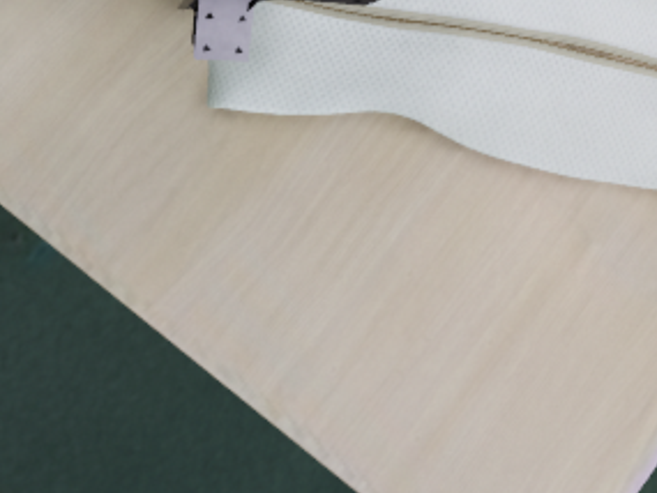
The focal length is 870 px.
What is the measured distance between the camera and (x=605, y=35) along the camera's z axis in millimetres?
522

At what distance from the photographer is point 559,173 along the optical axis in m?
0.54

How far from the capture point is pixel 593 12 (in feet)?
1.69

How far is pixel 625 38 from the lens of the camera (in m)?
0.53

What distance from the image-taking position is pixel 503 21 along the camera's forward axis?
51.0cm

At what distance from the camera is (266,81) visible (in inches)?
19.82

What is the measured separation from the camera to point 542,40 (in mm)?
518

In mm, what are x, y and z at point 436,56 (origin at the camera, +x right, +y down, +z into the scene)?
(65, -115, 511)

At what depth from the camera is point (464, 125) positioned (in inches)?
20.40

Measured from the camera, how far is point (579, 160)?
0.54 m
